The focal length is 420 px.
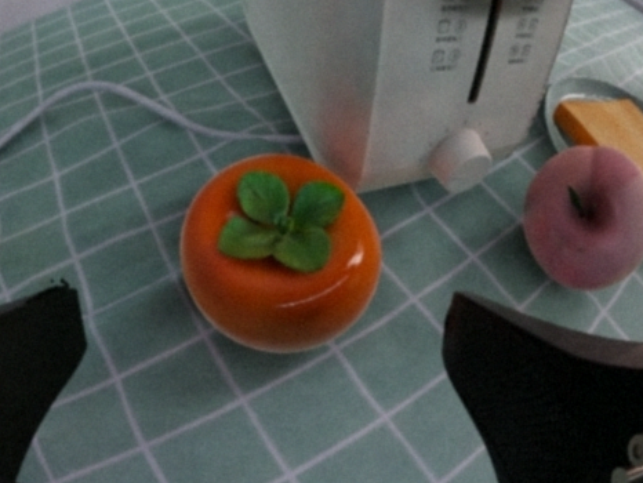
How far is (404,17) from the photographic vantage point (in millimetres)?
132

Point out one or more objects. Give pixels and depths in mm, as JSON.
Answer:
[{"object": "orange persimmon", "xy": [272, 278], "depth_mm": 143}, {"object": "pink peach", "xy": [576, 202], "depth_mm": 173}]

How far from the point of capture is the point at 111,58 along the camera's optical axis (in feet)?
1.02

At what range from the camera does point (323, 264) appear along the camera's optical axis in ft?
0.47

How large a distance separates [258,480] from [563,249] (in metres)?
0.17

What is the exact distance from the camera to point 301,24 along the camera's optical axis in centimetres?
17.2

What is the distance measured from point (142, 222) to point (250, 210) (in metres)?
0.09

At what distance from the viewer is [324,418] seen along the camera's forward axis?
0.550 feet

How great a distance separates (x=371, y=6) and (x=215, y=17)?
291mm

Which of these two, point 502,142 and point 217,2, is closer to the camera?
point 502,142

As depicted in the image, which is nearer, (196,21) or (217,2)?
(196,21)

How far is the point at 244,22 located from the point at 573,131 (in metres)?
0.30

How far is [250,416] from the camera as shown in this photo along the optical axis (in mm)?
162

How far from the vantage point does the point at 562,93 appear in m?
0.31

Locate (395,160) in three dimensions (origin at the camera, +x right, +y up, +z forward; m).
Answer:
(0.035, 0.037, 0.190)

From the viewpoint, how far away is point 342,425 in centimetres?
16.6

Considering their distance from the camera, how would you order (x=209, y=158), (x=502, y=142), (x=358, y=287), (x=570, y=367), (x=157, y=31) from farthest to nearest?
1. (x=157, y=31)
2. (x=209, y=158)
3. (x=502, y=142)
4. (x=358, y=287)
5. (x=570, y=367)

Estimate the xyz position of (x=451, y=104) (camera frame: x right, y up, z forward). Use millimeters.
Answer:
(59, 60, 172)
